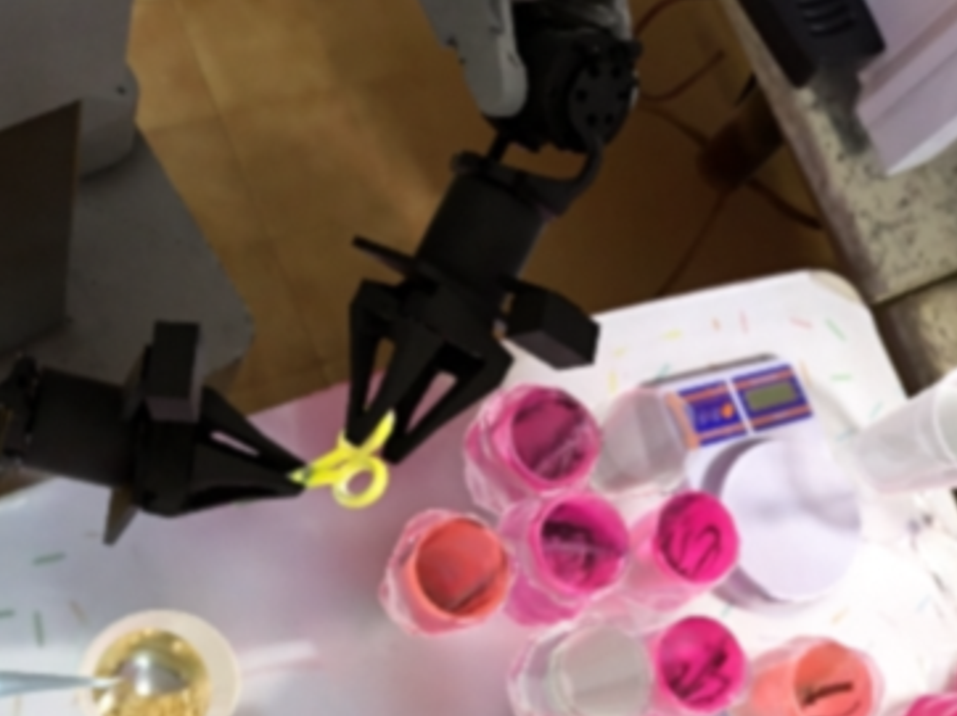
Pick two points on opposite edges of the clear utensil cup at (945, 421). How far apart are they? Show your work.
Real span ≈ 9.6 cm
Edges: (942, 381), (951, 488)
Span in pixels = √((951 − 942)² + (488 − 381)²) = 107 px
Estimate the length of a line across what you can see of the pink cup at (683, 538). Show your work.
Real span ≈ 10.5 cm
Edges: (666, 612), (694, 491)
Span in pixels = √((694 − 666)² + (612 − 491)²) = 124 px
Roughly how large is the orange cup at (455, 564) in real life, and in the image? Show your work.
Real span ≈ 10.1 cm
Edges: (421, 633), (479, 518)
Span in pixels = √((479 − 421)² + (633 − 518)²) = 129 px
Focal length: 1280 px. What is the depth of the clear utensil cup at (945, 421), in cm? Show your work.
Depth = focal length × real span ÷ span in pixels = 1280 × 9.6 ÷ 107 = 114.8 cm
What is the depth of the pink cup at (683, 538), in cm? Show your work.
Depth = focal length × real span ÷ span in pixels = 1280 × 10.5 ÷ 124 = 108.4 cm
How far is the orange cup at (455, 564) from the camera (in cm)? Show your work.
Depth = focal length × real span ÷ span in pixels = 1280 × 10.1 ÷ 129 = 100.2 cm
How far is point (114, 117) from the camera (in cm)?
141.0
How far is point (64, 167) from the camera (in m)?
1.10
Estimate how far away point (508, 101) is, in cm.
66.1
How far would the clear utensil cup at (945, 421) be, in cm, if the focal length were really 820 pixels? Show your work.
Depth = focal length × real span ÷ span in pixels = 820 × 9.6 ÷ 107 = 73.6 cm
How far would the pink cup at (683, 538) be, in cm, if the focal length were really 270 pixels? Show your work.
Depth = focal length × real span ÷ span in pixels = 270 × 10.5 ÷ 124 = 22.9 cm
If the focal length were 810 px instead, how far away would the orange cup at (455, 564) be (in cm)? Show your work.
Depth = focal length × real span ÷ span in pixels = 810 × 10.1 ÷ 129 = 63.4 cm
